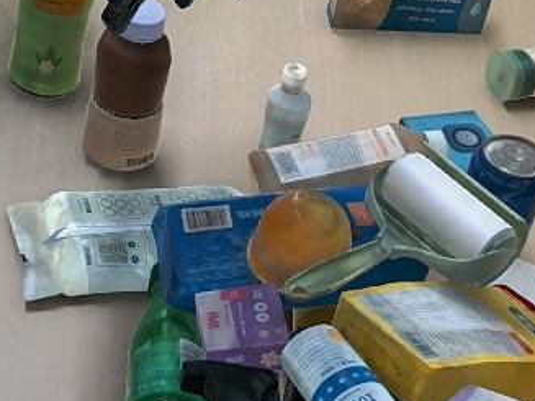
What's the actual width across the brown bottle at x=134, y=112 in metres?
Around 0.06 meters across.
